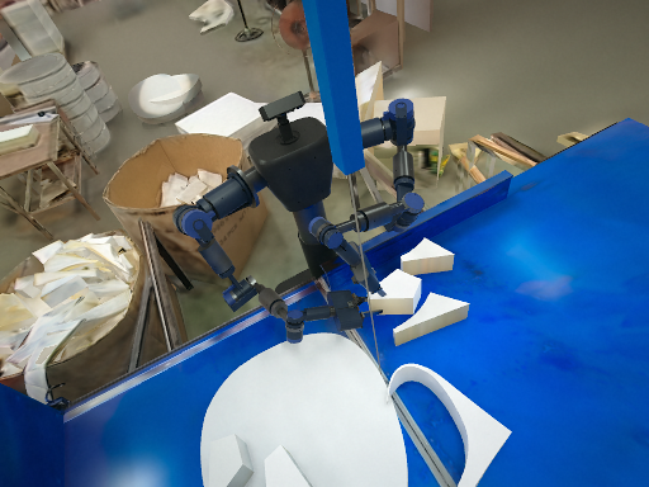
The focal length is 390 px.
1. Is the small white foam scrap @ (232, 466) less than 2 metres out from the lens?
Yes.
2. Length of the straight line joining the curved white strip @ (474, 438) and the flat metal strip @ (241, 325), in meters? Tell me briefly.
1.00 metres
3. Of the curved white strip @ (474, 438) and the flat metal strip @ (241, 325), which one is farther from the camera? Tell me briefly.
It would be the flat metal strip.
4. Along the viewing direction, how far away is point (558, 337), in meters? Tell me briefly.
1.41 metres, roughly.
